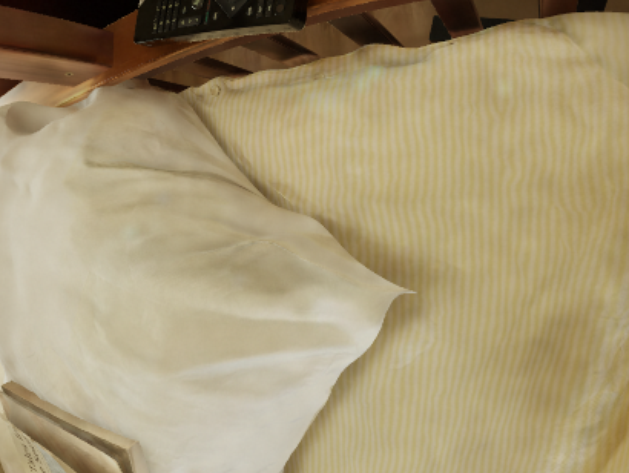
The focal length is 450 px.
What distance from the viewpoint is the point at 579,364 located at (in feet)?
0.910

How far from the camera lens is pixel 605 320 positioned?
266 millimetres

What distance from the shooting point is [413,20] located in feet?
3.705

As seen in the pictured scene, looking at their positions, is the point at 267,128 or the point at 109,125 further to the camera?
the point at 267,128

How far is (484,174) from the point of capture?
0.333 meters

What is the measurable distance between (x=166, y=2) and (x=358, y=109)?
18.7 centimetres

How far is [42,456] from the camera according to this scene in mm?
373

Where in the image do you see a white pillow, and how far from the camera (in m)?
[112,197], 0.335 m

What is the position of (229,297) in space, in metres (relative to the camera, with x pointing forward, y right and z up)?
(0.295, -0.057, -0.040)

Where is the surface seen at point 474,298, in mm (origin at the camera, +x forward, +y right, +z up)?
(355, 133, -51)

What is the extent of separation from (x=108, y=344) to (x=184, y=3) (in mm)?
271

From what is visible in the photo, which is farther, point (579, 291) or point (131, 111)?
point (131, 111)

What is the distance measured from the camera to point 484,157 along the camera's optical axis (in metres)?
0.331

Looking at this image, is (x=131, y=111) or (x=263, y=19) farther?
(x=131, y=111)

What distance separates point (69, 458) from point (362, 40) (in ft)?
1.637

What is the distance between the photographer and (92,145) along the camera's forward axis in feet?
1.129

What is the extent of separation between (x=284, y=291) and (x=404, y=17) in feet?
3.595

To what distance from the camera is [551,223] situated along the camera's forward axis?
1.002 ft
